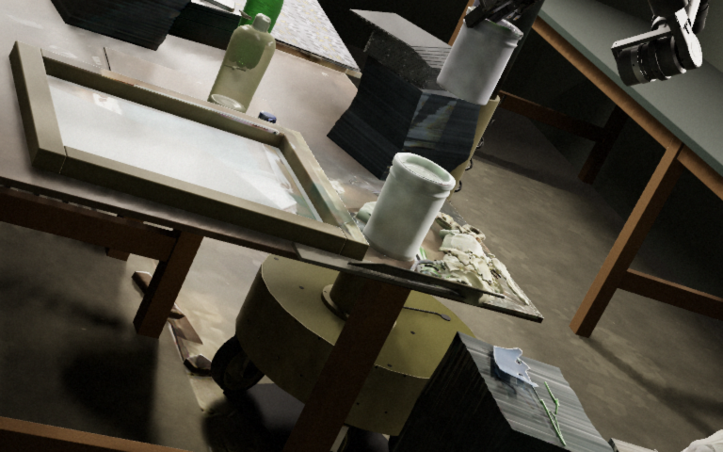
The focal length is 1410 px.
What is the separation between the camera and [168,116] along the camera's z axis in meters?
2.536

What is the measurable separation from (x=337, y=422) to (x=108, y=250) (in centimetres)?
142.3

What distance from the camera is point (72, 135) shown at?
7.344 ft

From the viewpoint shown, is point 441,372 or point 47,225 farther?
point 47,225

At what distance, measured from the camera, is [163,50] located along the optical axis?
291.1 centimetres

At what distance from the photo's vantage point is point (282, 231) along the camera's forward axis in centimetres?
223.3

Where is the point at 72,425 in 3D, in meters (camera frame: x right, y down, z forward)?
(-0.624, 0.430, 3.049)

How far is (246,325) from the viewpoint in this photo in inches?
129.17

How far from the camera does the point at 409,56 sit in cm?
274.9

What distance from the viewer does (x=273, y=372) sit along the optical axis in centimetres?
318.4

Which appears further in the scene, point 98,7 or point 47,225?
point 47,225

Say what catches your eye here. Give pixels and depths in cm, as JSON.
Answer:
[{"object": "paint jar", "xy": [490, 54], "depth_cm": 255.7}, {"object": "white jar", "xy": [405, 205], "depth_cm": 236.5}, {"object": "beige bottle", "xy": [238, 78], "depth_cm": 262.9}]

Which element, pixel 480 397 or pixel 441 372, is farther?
pixel 441 372

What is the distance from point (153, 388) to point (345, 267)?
4.029ft

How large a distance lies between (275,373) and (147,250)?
1.656 ft

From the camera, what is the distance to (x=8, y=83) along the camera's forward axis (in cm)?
235.2

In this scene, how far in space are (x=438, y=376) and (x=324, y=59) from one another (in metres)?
0.972

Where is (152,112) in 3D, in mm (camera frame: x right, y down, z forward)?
(-372, -202, 2516)
